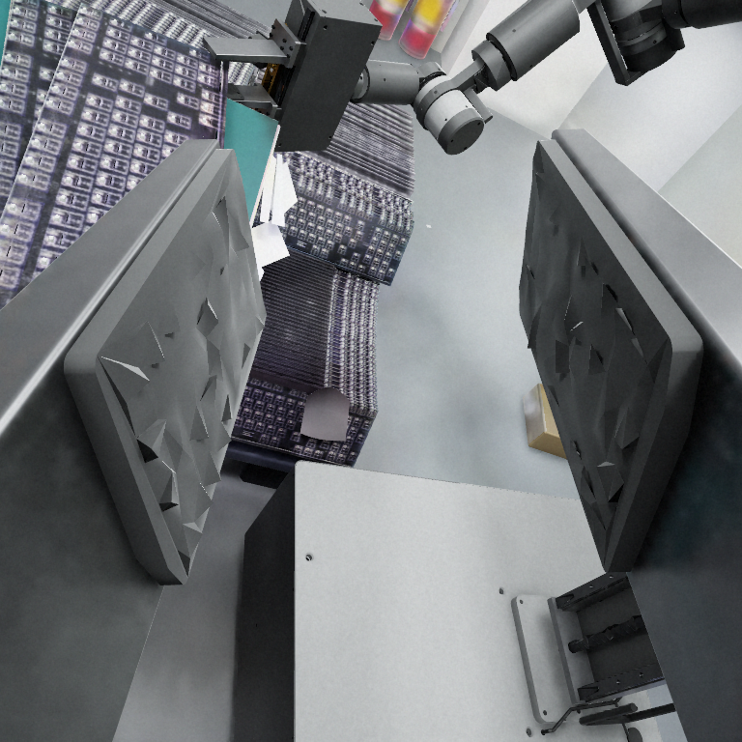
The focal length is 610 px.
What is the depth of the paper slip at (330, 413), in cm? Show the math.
Actual size ≈ 7.5 cm
Opposite edges: (304, 411), (347, 415)
Size in pixels = sqrt((347 - 304)^2 + (415 - 411)^2) = 43 px
Distance = focal length * actual size / size in pixels = 610 * 7.5 / 43 = 106.4 cm
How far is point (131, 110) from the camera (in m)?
0.471
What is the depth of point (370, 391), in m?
1.089
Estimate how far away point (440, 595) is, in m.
0.877
